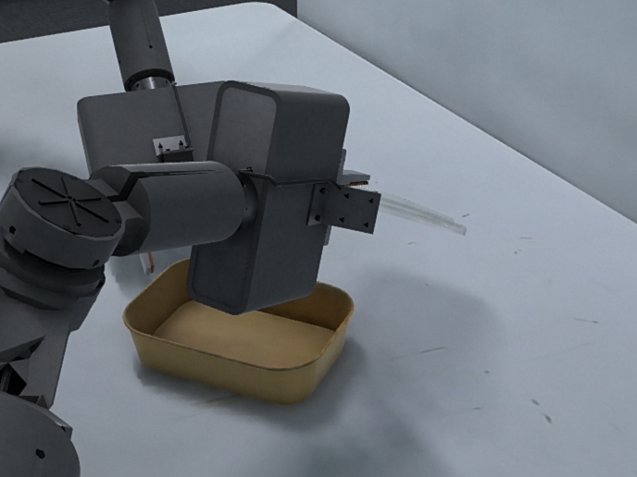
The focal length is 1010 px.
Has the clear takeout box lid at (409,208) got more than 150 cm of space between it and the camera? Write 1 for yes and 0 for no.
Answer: 0
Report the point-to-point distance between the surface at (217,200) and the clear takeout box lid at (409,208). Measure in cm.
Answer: 20.2
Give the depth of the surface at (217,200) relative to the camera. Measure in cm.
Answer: 55.4
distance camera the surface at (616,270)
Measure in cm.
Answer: 89.8
